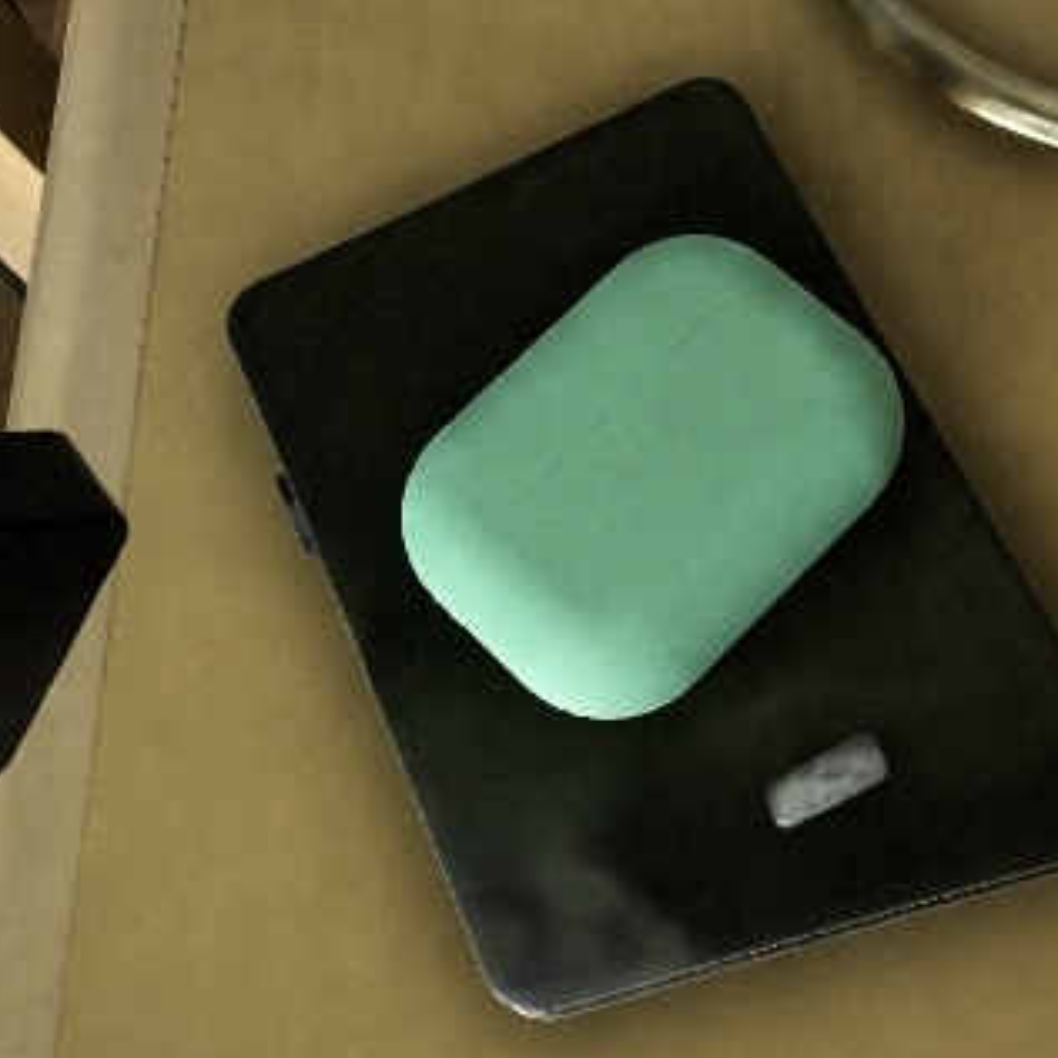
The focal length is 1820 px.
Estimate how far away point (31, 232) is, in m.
0.529
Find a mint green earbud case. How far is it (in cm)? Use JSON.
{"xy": [688, 480], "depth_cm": 21.4}
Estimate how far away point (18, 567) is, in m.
0.090
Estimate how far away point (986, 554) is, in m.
0.229
